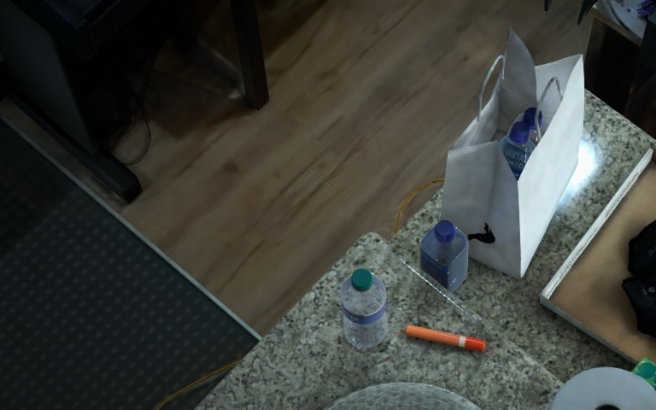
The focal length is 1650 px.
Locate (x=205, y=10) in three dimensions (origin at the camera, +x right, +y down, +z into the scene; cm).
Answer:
(-28.6, -45.4, 385.3)

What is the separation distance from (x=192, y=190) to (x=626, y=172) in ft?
4.10

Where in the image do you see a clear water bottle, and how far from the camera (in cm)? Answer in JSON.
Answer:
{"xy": [367, 333], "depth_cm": 238.2}

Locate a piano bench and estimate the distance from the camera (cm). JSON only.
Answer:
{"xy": [254, 83], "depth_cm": 361.9}

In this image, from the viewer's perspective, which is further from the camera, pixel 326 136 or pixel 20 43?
pixel 326 136

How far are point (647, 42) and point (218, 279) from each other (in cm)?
118.1

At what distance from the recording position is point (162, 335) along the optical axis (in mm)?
3505

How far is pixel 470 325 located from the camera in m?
2.45

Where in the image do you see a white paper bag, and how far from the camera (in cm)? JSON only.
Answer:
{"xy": [533, 206], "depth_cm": 245.3}

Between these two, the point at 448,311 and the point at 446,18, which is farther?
the point at 446,18

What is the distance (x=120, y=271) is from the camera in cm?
357.3

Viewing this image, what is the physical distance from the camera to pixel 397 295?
97.37 inches

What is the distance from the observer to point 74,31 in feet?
9.76

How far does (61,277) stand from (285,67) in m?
0.70

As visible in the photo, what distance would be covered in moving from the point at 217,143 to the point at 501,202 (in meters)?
1.37

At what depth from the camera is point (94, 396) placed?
3.45m

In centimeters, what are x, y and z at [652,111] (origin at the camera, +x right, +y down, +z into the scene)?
(72.5, -20.9, 369.2)

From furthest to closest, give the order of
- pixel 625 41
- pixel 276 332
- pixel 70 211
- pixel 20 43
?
1. pixel 70 211
2. pixel 20 43
3. pixel 625 41
4. pixel 276 332

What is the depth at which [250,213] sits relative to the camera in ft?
11.88

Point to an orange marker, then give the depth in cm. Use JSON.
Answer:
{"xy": [424, 333], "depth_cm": 242.8}

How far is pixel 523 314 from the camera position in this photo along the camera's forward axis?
2.58 meters
